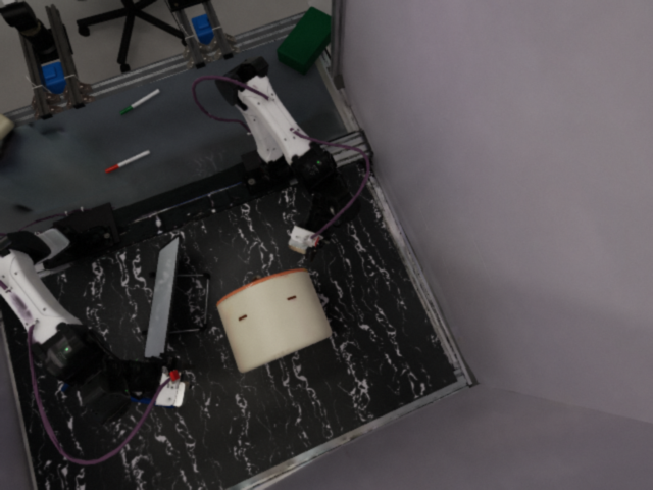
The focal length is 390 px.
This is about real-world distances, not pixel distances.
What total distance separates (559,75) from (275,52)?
1033 mm

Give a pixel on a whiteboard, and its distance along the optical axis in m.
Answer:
(169,264), 0.971 m

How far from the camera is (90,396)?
615 millimetres

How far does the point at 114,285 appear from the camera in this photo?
1.098m

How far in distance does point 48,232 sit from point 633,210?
1128mm

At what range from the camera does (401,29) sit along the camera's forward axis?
2.545 ft

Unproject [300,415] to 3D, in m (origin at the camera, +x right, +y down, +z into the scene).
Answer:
(-0.069, 0.450, 1.019)

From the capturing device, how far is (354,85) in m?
1.175

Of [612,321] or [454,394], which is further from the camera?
[454,394]

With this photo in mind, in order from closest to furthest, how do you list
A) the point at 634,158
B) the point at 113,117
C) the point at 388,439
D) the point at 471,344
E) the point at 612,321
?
the point at 634,158 < the point at 612,321 < the point at 388,439 < the point at 471,344 < the point at 113,117

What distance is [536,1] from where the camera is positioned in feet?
1.544

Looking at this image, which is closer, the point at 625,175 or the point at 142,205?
the point at 625,175

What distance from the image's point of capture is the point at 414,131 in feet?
2.917

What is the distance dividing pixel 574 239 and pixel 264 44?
1.154 m

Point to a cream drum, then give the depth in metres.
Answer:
(266, 334), 0.826 metres

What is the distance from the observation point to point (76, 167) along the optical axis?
46.72 inches

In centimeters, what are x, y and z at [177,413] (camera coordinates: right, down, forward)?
(-39.3, 44.4, 101.7)

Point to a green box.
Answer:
(300, 55)

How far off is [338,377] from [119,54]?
2.049m

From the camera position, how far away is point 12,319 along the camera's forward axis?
1.073 metres
